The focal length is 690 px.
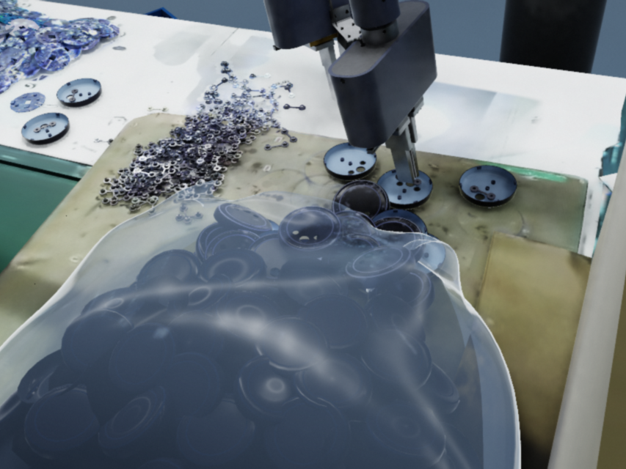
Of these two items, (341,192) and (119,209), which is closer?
(341,192)

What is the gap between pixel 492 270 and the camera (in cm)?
70.4

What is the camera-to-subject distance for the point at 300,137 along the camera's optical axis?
0.904 metres

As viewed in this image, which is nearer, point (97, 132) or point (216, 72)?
point (97, 132)

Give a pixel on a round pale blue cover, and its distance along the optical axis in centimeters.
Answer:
[45,138], 94.7 centimeters

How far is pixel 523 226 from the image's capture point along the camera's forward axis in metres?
0.751

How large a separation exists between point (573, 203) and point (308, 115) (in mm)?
374

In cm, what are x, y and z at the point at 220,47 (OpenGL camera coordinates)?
(-14.8, 30.1, -110.4)

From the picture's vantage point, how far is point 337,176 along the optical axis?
82.7cm

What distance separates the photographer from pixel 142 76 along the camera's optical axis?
3.486 ft

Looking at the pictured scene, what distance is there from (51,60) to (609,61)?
6.234 feet

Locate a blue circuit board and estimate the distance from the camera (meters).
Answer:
[37, 98], 1.039 meters

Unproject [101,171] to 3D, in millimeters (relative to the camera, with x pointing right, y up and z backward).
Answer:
(-272, 81, -892)

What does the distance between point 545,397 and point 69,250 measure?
1.759 feet

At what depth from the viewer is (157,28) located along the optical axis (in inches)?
45.95

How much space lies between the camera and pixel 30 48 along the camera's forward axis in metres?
1.108

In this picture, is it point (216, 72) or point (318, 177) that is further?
point (216, 72)

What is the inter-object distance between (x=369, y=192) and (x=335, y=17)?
0.226m

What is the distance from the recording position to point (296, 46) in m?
0.825
